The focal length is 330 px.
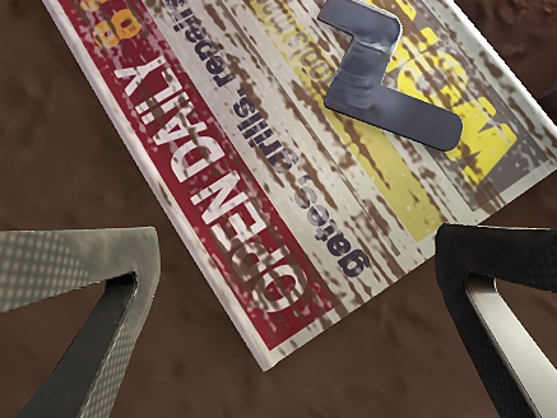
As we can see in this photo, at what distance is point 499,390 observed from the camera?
63 mm

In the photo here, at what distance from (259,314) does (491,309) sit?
0.189m

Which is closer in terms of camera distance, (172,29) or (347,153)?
(347,153)

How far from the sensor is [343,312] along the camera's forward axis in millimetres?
240

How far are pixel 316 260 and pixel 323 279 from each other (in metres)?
0.014

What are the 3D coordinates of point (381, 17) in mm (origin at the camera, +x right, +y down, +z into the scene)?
(88, -164, 274)

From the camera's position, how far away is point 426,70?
26.9 centimetres

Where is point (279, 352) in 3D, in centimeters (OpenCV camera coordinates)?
(0.1, 10.1, 23.6)

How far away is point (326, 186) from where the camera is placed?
10.00 inches

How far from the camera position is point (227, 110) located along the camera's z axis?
0.871 ft

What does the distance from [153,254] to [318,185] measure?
18.5 centimetres

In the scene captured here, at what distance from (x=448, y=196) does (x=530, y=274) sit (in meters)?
0.217

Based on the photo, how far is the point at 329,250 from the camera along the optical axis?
0.247m

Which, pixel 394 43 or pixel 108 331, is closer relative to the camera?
pixel 108 331

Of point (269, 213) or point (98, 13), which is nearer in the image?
point (269, 213)

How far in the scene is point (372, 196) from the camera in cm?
25.3

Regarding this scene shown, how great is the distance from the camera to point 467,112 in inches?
10.35

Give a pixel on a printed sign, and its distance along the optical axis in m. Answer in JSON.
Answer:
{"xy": [284, 264], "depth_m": 0.245}
